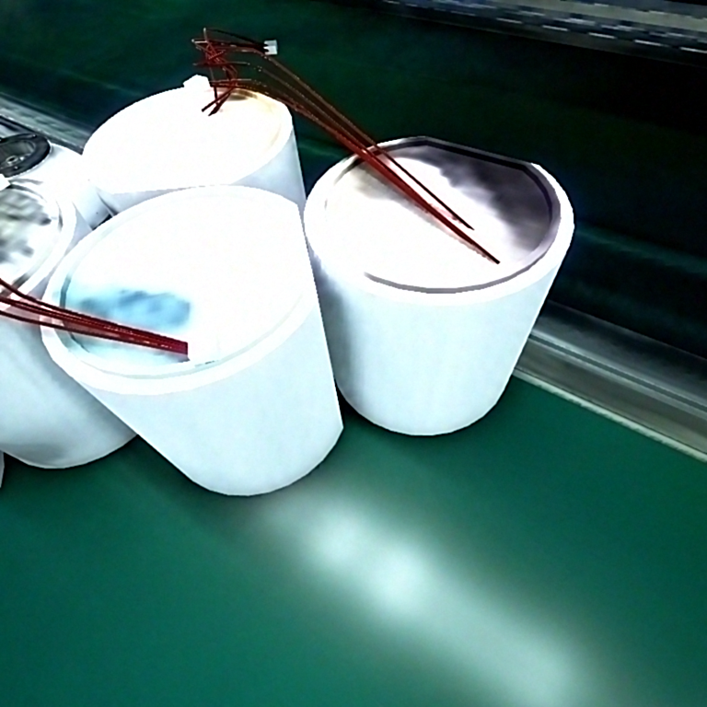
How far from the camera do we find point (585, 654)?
0.406 feet

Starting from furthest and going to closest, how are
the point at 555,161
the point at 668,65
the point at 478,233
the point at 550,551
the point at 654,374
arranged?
the point at 668,65 → the point at 555,161 → the point at 654,374 → the point at 550,551 → the point at 478,233

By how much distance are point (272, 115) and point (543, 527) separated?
17.5cm

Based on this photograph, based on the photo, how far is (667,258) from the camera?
0.21 metres

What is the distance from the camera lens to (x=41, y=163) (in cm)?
22.9

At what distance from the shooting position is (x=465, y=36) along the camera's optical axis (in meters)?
0.38

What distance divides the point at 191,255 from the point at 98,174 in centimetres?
6.0

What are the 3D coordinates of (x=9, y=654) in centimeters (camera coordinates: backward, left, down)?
(-13.3, 10.7, 9.4)

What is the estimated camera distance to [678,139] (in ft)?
0.89

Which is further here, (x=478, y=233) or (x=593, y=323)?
(x=593, y=323)

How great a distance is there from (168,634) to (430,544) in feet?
0.29

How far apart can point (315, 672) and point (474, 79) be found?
0.39 meters

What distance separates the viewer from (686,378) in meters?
0.17

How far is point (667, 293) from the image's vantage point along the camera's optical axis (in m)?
0.20

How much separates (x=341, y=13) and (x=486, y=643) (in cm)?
52.7

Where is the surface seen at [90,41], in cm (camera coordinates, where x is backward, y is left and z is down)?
(-43.1, 26.4, -31.3)

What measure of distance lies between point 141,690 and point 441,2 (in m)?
0.54

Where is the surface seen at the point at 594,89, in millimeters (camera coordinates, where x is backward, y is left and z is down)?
(-313, -176, -193)

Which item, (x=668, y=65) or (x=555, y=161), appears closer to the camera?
(x=555, y=161)

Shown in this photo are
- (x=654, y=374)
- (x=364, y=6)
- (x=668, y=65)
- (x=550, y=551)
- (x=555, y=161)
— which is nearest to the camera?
(x=550, y=551)

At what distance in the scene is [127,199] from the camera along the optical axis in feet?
0.46

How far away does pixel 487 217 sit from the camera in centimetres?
11.8

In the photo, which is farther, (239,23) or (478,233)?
(239,23)
